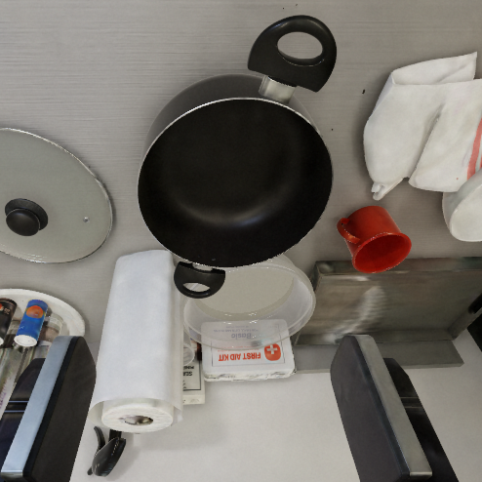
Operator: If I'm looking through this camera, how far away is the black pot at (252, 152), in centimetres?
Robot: That's 49.3 centimetres.
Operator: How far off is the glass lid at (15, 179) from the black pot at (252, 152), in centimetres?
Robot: About 33.5 centimetres apart.
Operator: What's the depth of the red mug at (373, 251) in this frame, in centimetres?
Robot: Roughly 61.1 centimetres from the viewpoint.
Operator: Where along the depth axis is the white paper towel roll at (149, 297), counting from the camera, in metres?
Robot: It's roughly 0.557 metres from the lens.
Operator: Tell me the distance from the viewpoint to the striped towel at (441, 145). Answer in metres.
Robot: It's 0.469 metres away.
